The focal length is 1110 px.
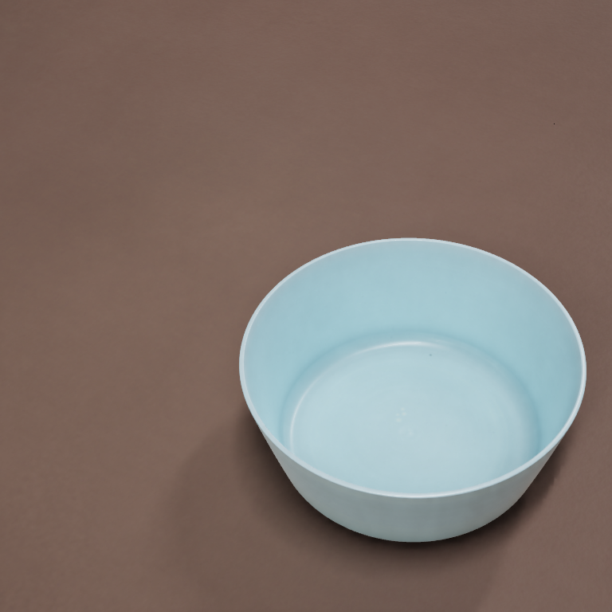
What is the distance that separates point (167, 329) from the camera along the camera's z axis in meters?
0.466

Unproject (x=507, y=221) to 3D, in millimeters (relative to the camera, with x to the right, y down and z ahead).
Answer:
(91, -38, 503)

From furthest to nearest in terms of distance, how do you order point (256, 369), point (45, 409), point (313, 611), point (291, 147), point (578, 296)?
point (291, 147) → point (578, 296) → point (45, 409) → point (256, 369) → point (313, 611)

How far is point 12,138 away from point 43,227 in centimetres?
7.6

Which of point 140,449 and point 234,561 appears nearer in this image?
point 234,561

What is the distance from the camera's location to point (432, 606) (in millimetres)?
370

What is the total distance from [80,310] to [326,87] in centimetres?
19.1

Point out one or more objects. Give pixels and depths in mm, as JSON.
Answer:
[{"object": "blue bowl", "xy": [480, 363], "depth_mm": 439}]

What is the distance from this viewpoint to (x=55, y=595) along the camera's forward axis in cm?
38.0

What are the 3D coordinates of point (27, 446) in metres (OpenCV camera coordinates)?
(-0.107, 0.054, 0.425)

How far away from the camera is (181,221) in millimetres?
513

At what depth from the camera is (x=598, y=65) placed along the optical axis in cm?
58.6

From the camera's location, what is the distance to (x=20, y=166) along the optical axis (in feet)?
1.800

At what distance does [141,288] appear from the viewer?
484 millimetres

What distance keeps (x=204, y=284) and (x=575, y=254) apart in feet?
0.534

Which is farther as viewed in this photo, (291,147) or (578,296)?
(291,147)

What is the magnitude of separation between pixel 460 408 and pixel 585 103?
0.215 metres

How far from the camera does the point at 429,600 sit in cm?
37.2
